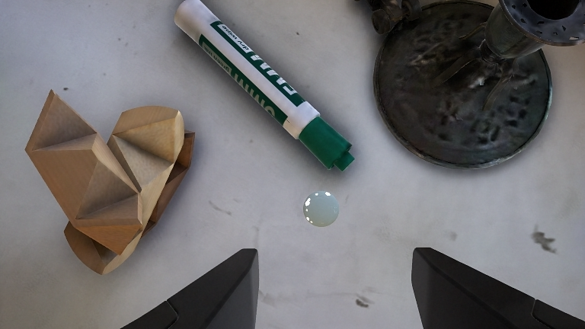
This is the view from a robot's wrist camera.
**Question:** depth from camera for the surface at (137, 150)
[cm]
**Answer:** 18.7

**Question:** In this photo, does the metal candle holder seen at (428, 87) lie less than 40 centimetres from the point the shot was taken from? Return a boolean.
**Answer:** True

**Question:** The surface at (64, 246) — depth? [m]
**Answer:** 0.217

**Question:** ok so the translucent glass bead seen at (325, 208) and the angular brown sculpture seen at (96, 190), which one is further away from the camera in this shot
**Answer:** translucent glass bead

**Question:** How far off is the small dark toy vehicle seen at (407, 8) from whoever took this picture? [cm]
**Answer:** 22.4

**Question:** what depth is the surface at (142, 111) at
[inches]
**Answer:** 7.2

